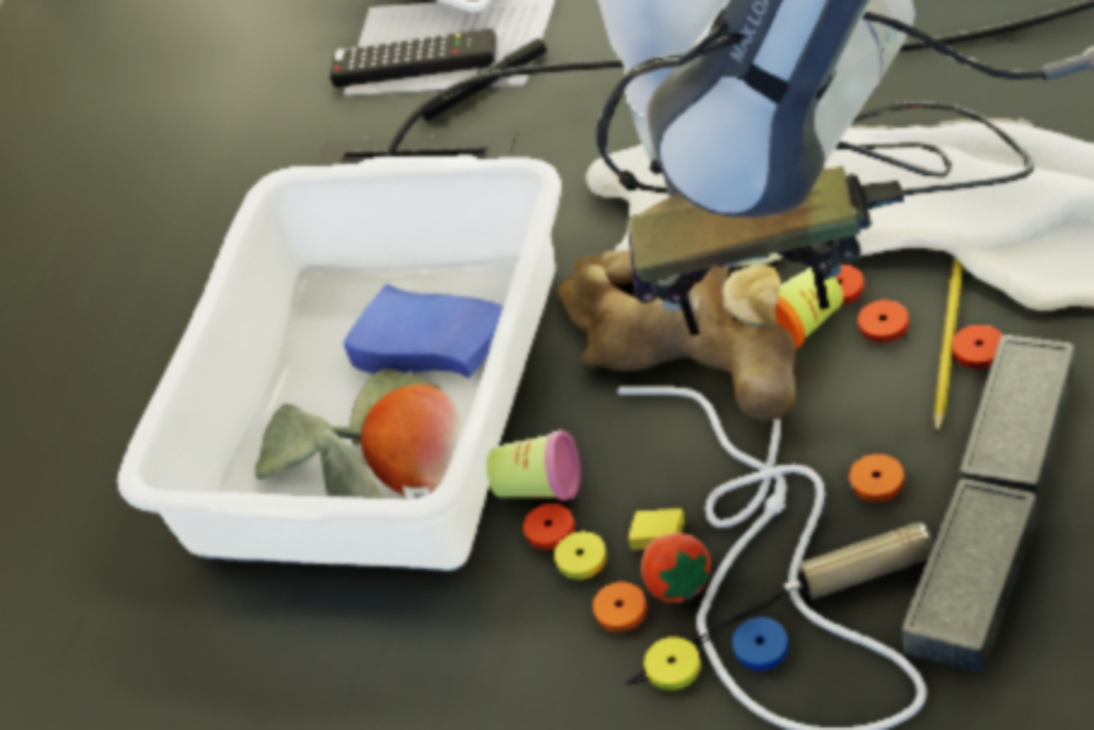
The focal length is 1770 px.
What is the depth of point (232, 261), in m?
1.411
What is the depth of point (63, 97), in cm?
183.4
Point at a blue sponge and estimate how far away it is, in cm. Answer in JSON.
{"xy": [415, 328], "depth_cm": 140.6}
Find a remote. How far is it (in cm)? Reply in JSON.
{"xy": [439, 59], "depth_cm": 165.6}
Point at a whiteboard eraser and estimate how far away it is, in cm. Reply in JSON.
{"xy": [1030, 401], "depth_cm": 118.9}
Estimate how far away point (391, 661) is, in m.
1.229
